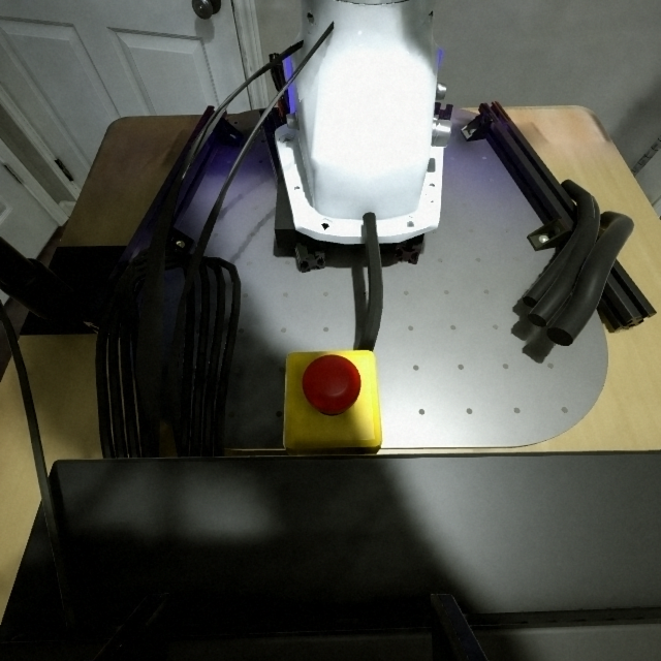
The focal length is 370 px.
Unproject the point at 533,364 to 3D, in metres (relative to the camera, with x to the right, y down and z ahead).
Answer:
(0.183, 0.030, 0.331)

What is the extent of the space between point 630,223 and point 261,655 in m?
0.439

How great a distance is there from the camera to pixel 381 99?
0.956 feet

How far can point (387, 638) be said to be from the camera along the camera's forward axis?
0.158 m

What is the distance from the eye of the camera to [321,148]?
0.998 feet

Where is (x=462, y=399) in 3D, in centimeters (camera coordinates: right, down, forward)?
(11.4, 5.9, 31.6)

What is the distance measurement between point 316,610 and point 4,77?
1.897 m

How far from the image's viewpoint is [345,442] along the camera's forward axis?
244mm

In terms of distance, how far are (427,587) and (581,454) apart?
0.120m

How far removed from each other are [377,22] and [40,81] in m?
1.590

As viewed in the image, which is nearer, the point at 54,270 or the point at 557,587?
the point at 557,587

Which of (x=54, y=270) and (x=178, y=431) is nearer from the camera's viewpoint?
(x=178, y=431)

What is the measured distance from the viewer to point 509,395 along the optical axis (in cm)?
31.7

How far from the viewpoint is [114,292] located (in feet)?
1.079

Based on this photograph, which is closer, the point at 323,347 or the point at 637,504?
the point at 637,504

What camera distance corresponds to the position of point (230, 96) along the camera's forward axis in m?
0.301

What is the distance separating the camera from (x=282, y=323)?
0.352 meters
